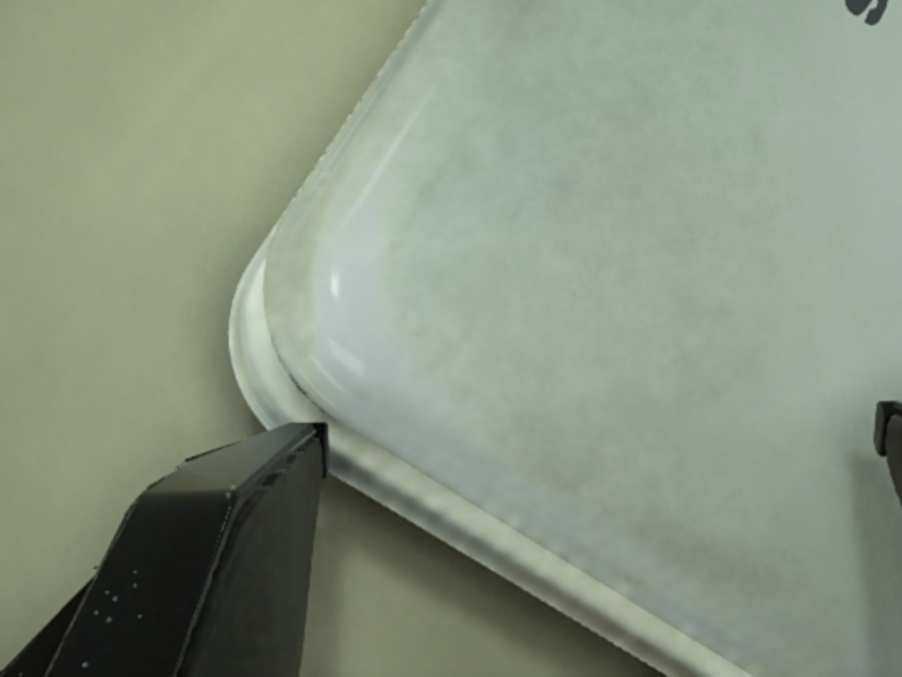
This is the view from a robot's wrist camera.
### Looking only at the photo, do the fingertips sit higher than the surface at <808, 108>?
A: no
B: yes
A

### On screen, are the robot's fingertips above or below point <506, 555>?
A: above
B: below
A

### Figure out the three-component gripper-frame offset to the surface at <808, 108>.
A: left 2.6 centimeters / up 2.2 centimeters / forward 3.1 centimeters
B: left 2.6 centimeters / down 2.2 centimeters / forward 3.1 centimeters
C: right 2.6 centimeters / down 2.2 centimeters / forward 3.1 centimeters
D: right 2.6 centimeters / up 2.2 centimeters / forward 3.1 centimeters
D

